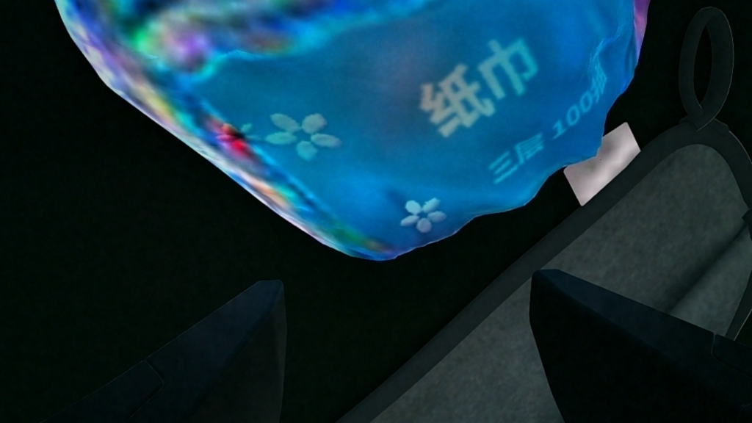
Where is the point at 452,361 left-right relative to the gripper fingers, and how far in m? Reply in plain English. From here, 0.024 m right.
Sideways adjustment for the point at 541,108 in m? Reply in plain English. Should be 0.035 m right.
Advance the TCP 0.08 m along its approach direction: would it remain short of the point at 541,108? no
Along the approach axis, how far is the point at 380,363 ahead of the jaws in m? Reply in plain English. Something like 0.081 m.
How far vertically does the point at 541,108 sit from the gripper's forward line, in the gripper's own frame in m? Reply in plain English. Shift 0.025 m up to line up.
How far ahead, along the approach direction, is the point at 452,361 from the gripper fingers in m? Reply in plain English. About 0.081 m along the axis.
